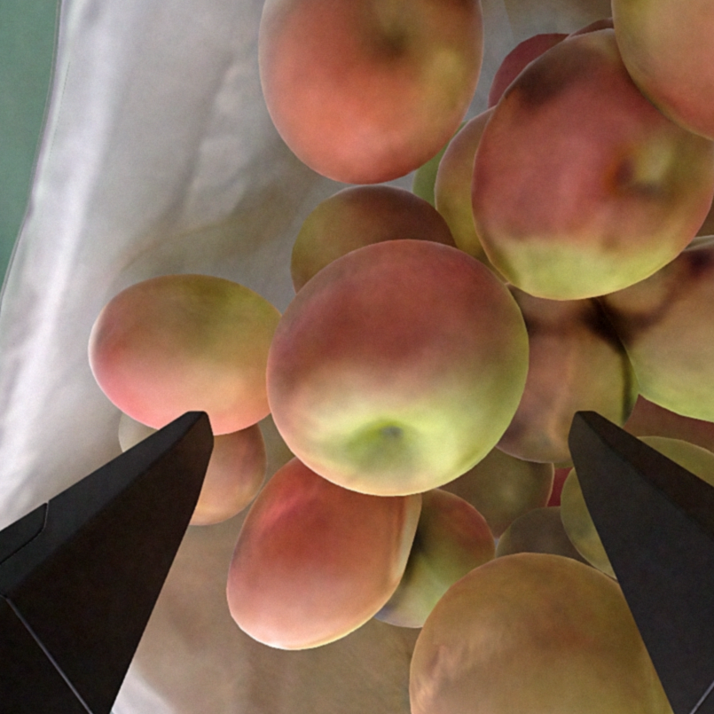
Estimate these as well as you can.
[request] How far away does the red apple seen at [298, 595] sit from the point where this was shot (metres)? Roughly is fine. Just the number.
[reply] 0.13
[request] Which object has the greater depth, point [451, 569] or point [86, 96]?
[reply] point [451, 569]
[request] I want to know how far the red apple seen at [298, 595] is from point [131, 407]. In metres, please. Roughly is fine. Just the number.
[reply] 0.08
[request] Tell me how far it is between point [421, 231] and point [451, 569]. In metres, please. Roughly is fine. Just the number.
[reply] 0.13
[request] Give me the range from the camera to point [469, 30]. In metres, please. Roughly is fine. Just the number.
[reply] 0.12
[request] Which is closest to the camera between point [421, 231] and point [131, 407]?
[reply] point [131, 407]
[request] I'd like to know which is nearer the camera: point [343, 557] or point [154, 658].
[reply] point [343, 557]
